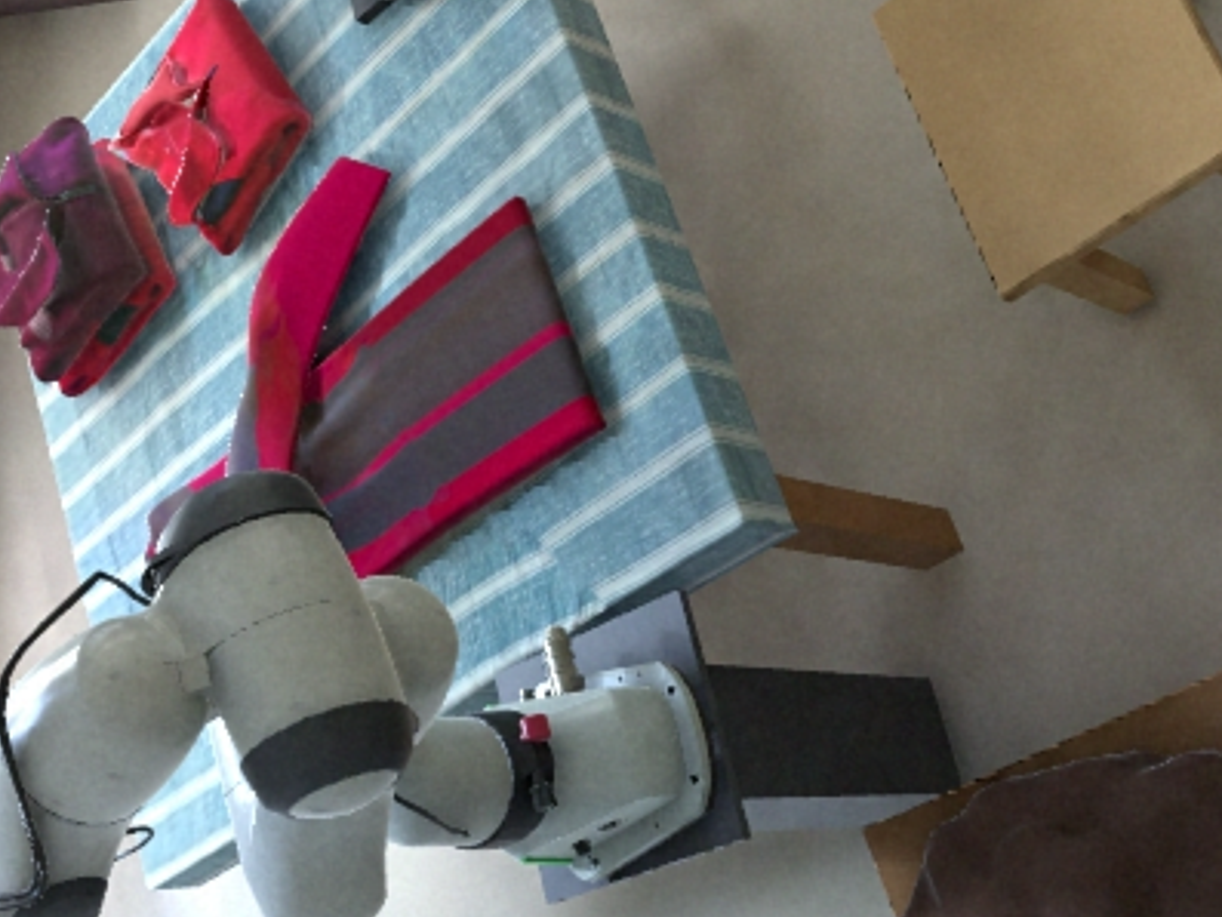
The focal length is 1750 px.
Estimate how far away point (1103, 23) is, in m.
1.562
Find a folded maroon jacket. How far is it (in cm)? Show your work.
Position in the image: (75, 244)
Opposite edges: (8, 157), (84, 344)
Apparent size = √((84 − 8)² + (344 − 157)²) = 202 px
Physical size ≈ 24.0 cm
Depth = focal length × physical size / apparent size = 1750 × 24.0 / 202 = 207.9 cm
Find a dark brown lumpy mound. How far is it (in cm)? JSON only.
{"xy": [1085, 893], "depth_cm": 140.4}
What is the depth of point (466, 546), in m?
1.749
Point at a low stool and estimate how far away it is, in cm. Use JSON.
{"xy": [1088, 47], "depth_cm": 157.1}
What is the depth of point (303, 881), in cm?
128.5
